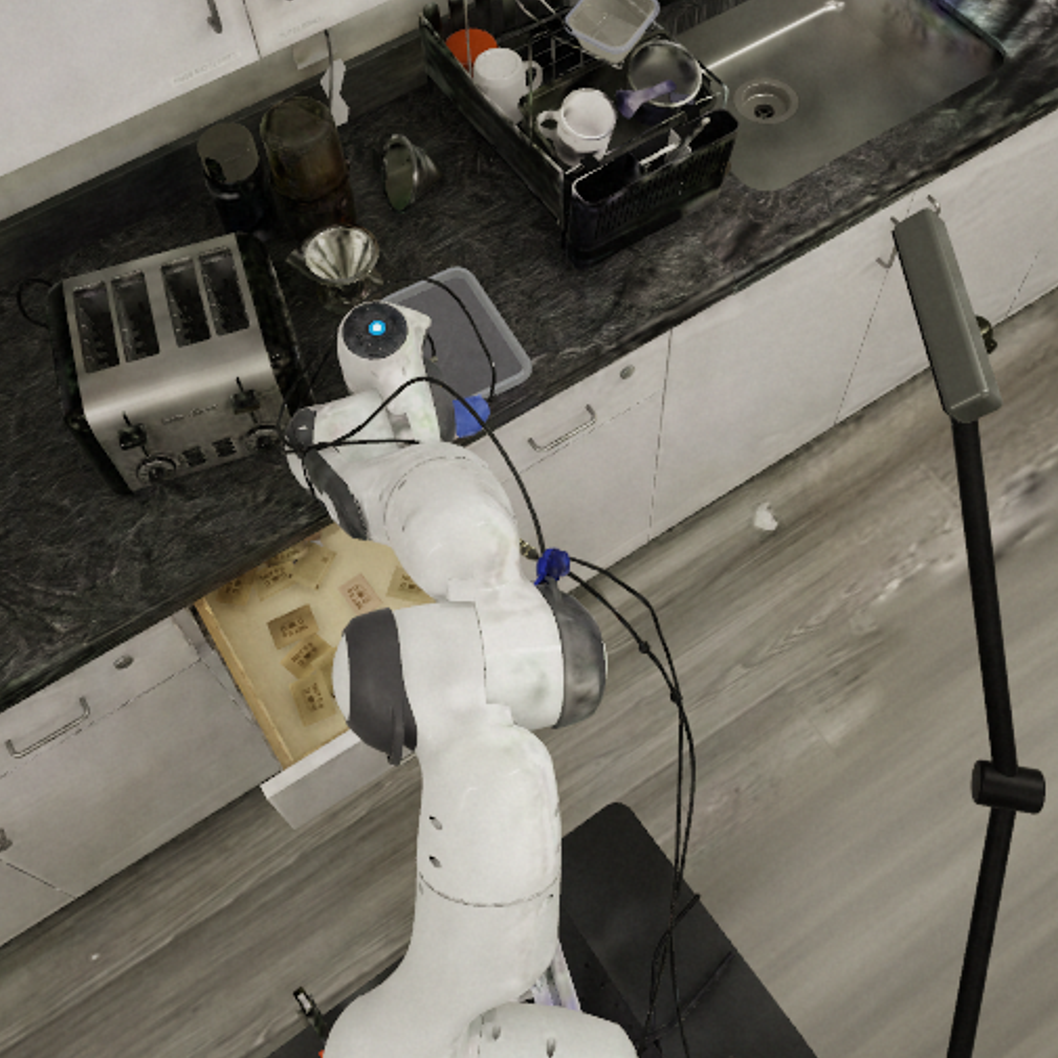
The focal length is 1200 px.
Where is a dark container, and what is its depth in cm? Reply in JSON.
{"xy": [229, 177], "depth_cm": 166.9}
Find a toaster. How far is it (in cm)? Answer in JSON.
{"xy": [162, 390], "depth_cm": 144.1}
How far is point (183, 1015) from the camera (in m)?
2.043
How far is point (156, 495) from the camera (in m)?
1.574
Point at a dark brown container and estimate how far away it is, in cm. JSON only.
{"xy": [315, 149], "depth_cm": 162.5}
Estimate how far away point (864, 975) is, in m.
2.032
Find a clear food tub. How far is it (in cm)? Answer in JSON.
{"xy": [623, 5], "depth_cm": 164.0}
